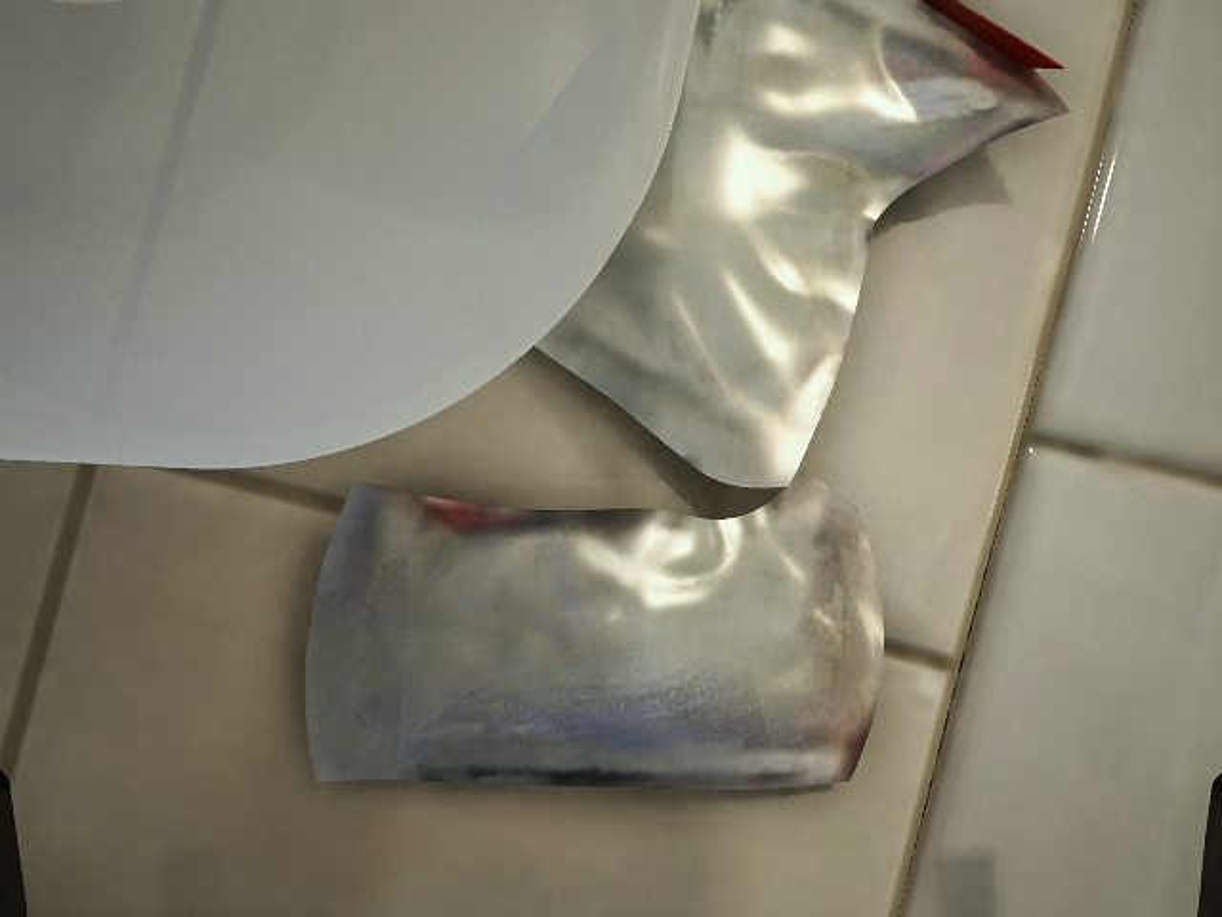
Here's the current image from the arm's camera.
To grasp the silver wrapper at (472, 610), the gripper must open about 3 cm.
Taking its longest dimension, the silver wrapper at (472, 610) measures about 7 cm.
